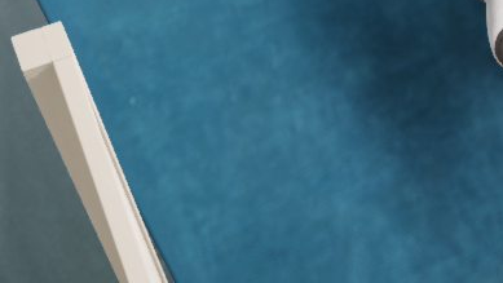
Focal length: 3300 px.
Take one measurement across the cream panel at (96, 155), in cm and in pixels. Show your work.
True size ~ 3.8 cm
Edges: (67, 168), (113, 149)
Apparent size = sqrt((113 - 67)**2 + (168 - 149)**2) = 50 px
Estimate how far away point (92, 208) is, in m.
2.612
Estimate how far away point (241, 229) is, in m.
3.225
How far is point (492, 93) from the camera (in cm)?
326.4
